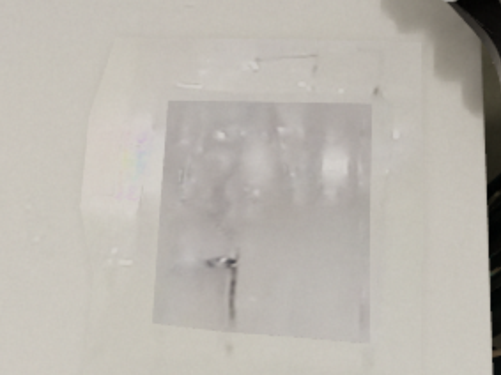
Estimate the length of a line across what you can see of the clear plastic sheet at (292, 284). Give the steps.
Real size ~ 22.3 cm
Endpoints: (94, 280), (421, 287)
Apparent size = sqrt((421 - 94)**2 + (287 - 280)**2) = 327 px
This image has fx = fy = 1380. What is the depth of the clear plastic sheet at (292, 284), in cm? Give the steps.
Depth = focal length * real size / apparent size = 1380 * 22.3 / 327 = 94.1 cm
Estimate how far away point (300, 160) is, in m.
0.99
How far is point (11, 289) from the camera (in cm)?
96.1
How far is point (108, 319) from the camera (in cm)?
94.4
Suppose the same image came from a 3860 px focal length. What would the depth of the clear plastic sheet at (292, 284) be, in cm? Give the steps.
Depth = focal length * real size / apparent size = 3860 * 22.3 / 327 = 263.2 cm
